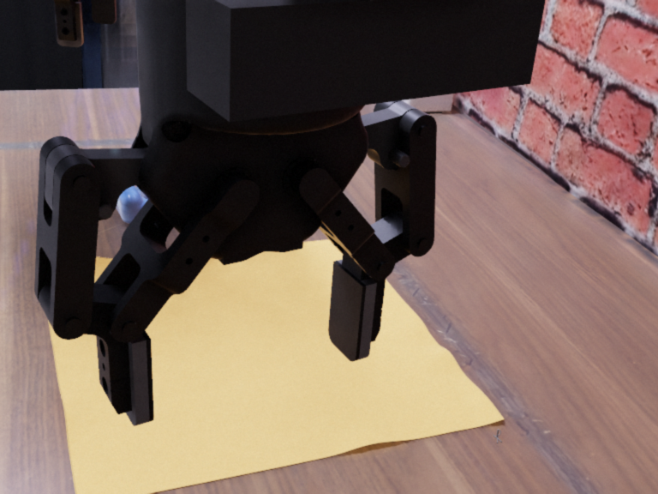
the spot at <514, 145> camera range: 113 centimetres
distance between the spot at <18, 95> and the spot at <603, 128>: 78 centimetres
camera range to the spot at <509, 112>: 113 centimetres
point-to-point distance the spot at <427, 422>–the spot at <514, 145>: 61 centimetres
lens-to-spot at <530, 69> distance: 23 centimetres
depth at the spot at <427, 422>: 61 centimetres
the spot at <18, 95> distance from lens: 117 centimetres
